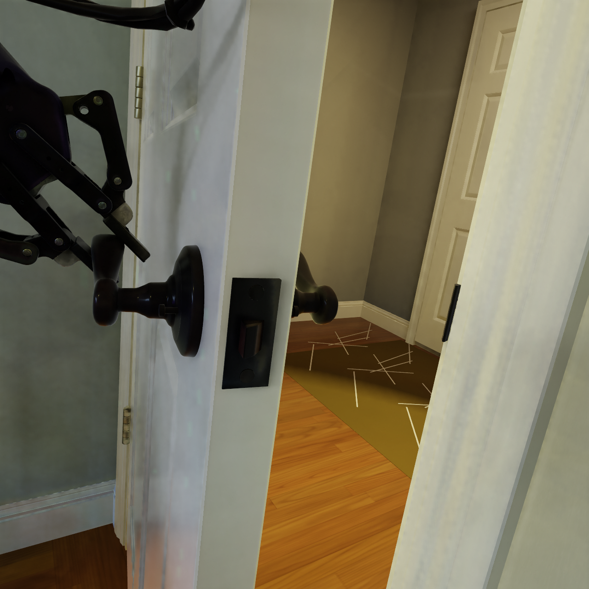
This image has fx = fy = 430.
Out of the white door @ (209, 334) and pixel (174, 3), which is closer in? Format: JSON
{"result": "pixel (174, 3)"}

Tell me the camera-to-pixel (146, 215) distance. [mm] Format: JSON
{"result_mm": 653}

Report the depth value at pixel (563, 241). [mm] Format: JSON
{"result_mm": 189}

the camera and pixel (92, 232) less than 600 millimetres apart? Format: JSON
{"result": false}

